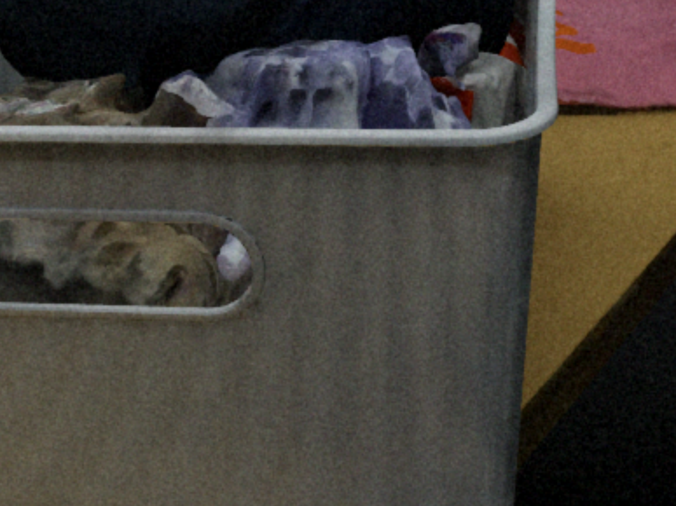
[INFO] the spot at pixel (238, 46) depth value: 672 millimeters
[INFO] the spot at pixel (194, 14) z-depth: 660 millimeters
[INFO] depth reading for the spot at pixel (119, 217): 496 millimeters
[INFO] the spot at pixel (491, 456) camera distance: 530 millimeters
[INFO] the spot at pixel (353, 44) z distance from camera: 674 millimeters
